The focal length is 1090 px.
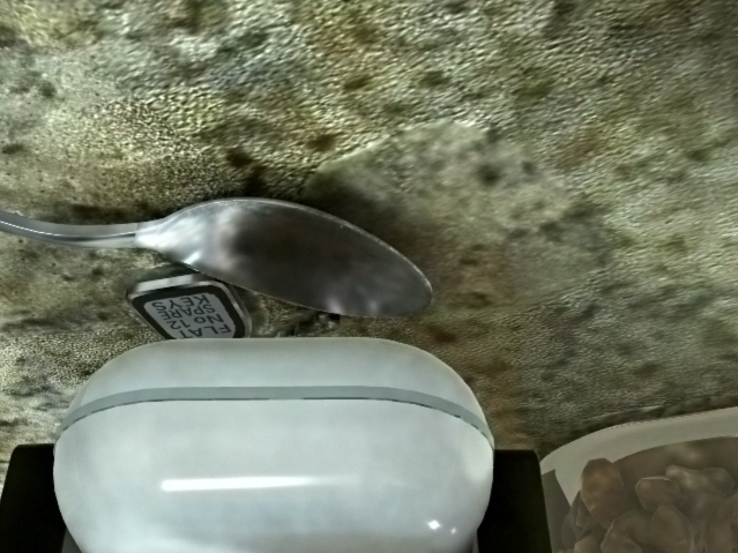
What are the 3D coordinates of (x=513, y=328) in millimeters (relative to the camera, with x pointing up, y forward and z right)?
(-13, 277, 37)

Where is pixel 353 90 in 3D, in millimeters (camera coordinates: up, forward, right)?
(35, 204, -3)

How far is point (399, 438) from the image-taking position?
100mm

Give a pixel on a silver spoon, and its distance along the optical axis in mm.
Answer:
(231, 244), 240 mm

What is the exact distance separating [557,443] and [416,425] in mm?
244

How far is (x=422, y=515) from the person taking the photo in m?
0.101

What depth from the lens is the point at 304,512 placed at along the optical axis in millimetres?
99

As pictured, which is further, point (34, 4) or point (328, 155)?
point (328, 155)

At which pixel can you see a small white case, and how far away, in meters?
(194,449), 0.099 meters

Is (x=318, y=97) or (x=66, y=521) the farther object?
(x=318, y=97)

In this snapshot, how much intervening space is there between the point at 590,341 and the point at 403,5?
12.7 centimetres

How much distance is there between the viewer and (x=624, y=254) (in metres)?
0.250

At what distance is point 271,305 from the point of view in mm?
267

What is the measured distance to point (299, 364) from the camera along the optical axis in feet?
0.340

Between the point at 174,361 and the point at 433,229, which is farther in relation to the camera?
the point at 433,229

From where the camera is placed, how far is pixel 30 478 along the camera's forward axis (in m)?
0.113

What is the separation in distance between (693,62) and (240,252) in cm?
10.3

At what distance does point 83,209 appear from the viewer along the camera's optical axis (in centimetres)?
23.4

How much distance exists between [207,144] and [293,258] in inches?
1.51
